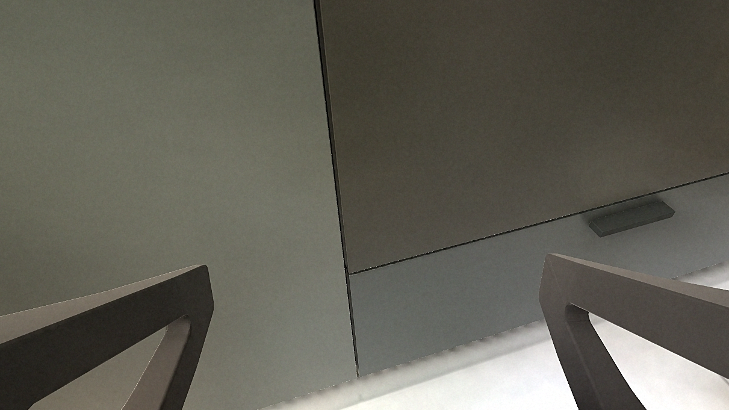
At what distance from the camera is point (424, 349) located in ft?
2.197

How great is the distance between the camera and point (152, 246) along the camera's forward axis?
0.377 metres

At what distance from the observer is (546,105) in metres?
0.404

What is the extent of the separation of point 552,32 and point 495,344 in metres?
0.584

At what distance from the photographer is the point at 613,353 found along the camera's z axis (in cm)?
75.2

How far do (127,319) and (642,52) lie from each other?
468mm

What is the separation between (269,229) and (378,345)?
0.985 ft

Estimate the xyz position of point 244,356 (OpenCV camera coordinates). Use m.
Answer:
(-0.150, 0.189, 0.532)

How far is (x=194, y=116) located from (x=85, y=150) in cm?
7.8

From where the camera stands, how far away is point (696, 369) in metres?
0.723

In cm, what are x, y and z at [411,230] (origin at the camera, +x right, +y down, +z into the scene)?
(5.2, 2.8, 46.7)

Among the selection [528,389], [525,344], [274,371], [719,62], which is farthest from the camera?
[525,344]

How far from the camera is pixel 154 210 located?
0.353 m

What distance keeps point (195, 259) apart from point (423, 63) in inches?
10.65

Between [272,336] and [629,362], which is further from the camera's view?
[629,362]

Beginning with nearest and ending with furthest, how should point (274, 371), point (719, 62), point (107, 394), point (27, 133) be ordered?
point (27, 133) → point (719, 62) → point (107, 394) → point (274, 371)

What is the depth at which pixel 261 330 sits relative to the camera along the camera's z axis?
508 millimetres

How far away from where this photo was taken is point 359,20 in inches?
11.78

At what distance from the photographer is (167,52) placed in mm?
277

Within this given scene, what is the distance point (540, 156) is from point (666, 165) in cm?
20.7

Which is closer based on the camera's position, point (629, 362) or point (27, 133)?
point (27, 133)

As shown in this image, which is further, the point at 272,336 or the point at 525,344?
the point at 525,344

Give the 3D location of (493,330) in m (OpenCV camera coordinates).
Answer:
(0.214, 0.208, 0.700)
